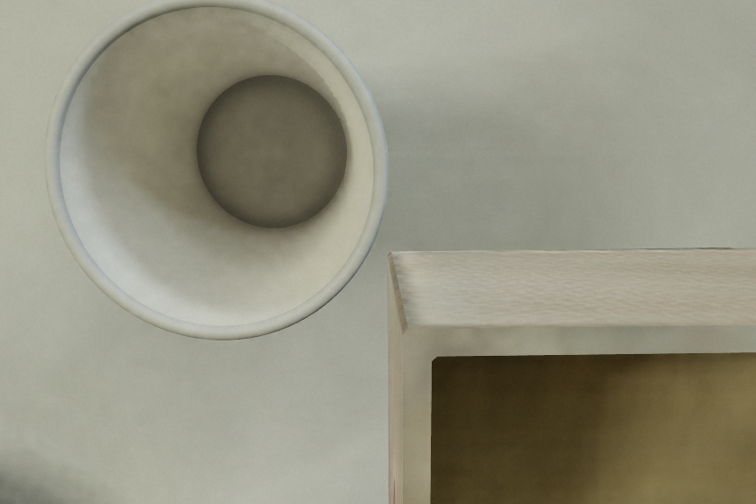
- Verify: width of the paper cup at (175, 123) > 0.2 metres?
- No
